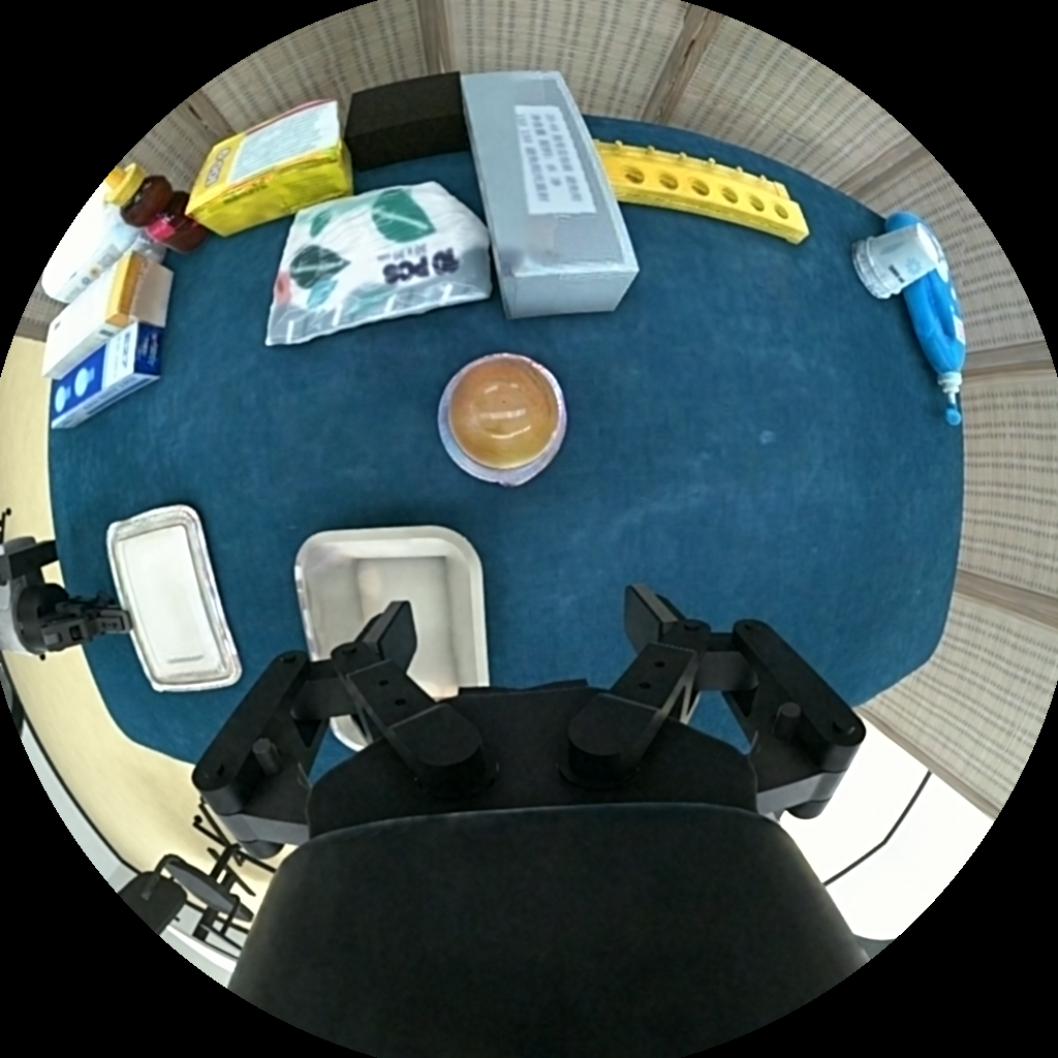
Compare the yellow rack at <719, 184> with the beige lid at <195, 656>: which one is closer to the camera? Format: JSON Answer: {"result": "yellow rack"}
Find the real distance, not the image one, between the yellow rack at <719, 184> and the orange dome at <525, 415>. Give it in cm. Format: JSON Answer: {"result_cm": 30.2}
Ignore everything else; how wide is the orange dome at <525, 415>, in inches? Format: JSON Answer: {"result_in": 3.5}
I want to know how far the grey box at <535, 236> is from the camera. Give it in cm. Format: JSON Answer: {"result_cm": 17.9}
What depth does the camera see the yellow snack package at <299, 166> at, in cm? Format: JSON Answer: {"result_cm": 15.2}
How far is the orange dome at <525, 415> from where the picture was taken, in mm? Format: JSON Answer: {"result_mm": 203}
